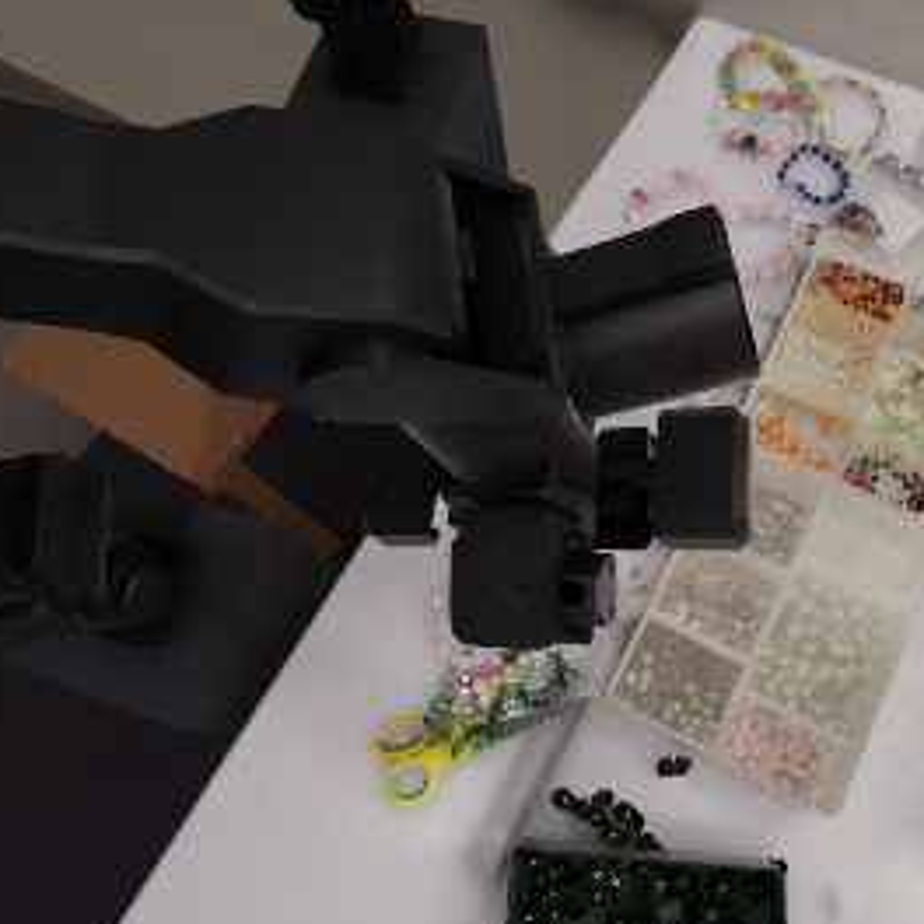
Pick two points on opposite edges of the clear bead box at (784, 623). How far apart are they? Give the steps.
True size ≈ 17.4 cm
Edge pixels: (717, 761), (849, 490)
Size in the image = sqrt((849 - 717)^2 + (761 - 490)^2) = 301 px
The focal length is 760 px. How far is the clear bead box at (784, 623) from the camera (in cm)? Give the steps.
Depth = focal length * true size / size in the image = 760 * 17.4 / 301 = 43.9 cm
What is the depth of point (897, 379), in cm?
50.6
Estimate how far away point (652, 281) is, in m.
0.22
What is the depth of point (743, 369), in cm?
23.8
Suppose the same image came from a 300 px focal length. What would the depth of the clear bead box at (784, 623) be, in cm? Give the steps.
Depth = focal length * true size / size in the image = 300 * 17.4 / 301 = 17.3 cm
